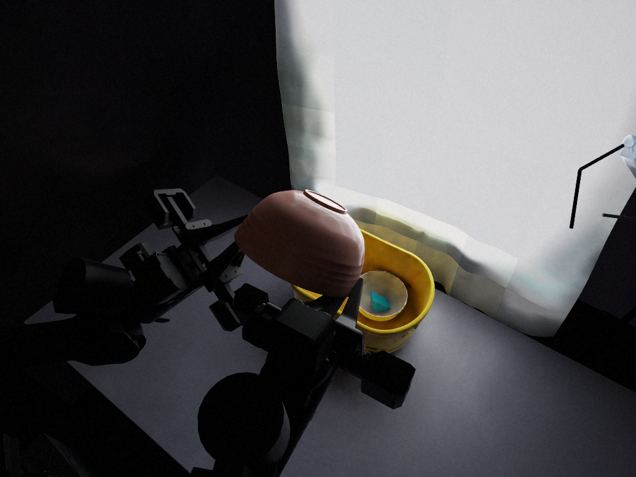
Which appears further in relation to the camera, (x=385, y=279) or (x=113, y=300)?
(x=385, y=279)

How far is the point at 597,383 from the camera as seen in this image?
0.81 m

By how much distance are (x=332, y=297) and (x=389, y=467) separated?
0.47m

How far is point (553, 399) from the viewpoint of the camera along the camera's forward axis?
2.592ft

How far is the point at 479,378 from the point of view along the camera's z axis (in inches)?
32.14

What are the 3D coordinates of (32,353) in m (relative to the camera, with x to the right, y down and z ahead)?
(-0.323, 0.130, 0.458)

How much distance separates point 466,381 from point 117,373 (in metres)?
0.70

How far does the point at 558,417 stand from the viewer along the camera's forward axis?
768mm

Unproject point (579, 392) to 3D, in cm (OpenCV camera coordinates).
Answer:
(51.6, 30.3, 79.9)

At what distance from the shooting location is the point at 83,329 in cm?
49.6

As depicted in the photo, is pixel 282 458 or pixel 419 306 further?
pixel 419 306

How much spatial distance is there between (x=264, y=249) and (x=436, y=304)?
64.3 centimetres

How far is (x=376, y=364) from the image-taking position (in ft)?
1.15

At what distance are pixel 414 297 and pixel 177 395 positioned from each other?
0.53 meters

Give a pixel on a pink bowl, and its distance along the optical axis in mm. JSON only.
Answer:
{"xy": [284, 225], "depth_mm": 390}

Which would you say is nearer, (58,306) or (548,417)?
(58,306)

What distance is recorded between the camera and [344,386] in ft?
2.64

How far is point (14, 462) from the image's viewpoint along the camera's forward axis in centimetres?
59.7
